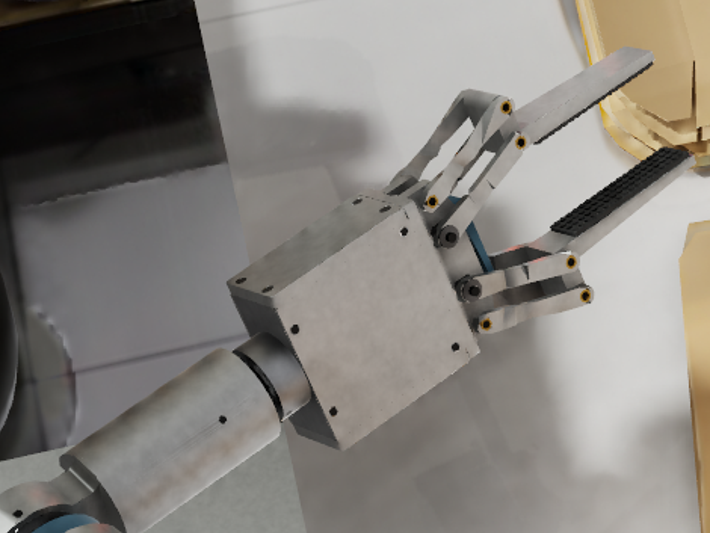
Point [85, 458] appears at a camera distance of five feet.
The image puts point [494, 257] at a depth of five feet.
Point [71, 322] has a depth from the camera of nine feet.
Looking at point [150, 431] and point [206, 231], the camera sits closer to point [150, 431].
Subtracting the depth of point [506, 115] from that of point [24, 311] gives four feet.
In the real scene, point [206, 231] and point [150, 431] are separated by five feet, point to point.
